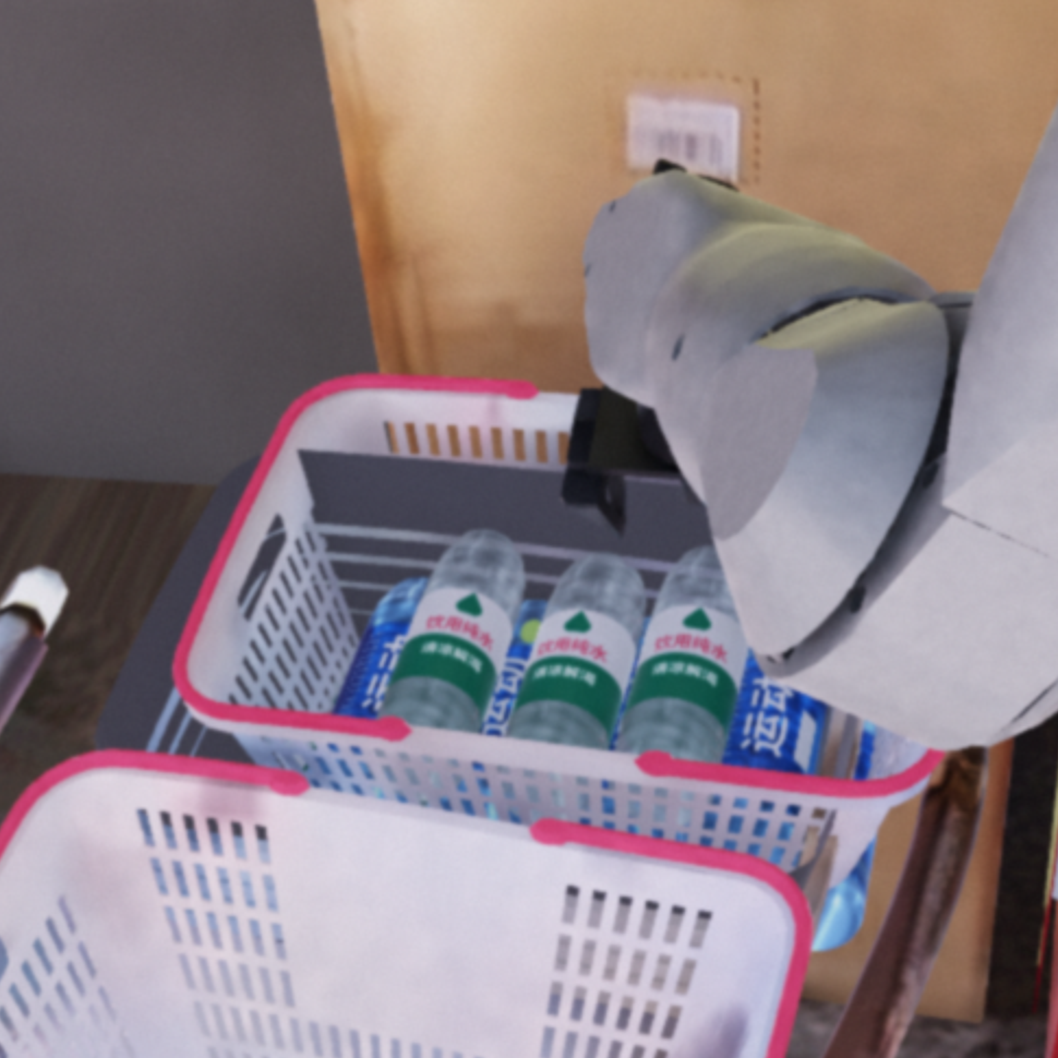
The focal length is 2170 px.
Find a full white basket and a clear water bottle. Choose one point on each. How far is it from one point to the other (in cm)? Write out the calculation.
Full white basket: at (352, 402), depth ≈ 141.6 cm
Clear water bottle: at (594, 657), depth ≈ 130.7 cm
Difference in the image plane ≈ 22.7 cm
Depth difference = 141.6 - 130.7 = 10.9 cm
Distance = √(difference in the image plane² + depth difference²) = √(22.7² + 10.9²) = 25.2 cm
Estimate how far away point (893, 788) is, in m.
1.139
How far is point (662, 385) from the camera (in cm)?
77.9
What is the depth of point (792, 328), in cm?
65.1
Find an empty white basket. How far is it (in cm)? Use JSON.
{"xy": [374, 958], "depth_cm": 122.6}
